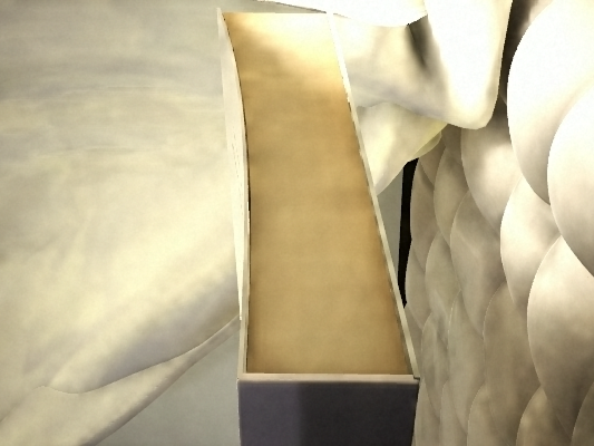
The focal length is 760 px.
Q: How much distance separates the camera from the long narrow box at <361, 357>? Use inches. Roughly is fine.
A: Approx. 3 inches.
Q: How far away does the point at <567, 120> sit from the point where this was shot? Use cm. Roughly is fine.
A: Approx. 22 centimetres.
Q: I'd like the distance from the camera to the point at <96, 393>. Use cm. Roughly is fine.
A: Approx. 40 centimetres.
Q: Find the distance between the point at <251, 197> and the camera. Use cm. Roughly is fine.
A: Approx. 11 centimetres.
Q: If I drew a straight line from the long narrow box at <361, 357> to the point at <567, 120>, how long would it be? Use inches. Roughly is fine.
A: Approx. 6 inches.
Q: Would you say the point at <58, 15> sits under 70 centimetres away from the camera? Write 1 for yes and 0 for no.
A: 1
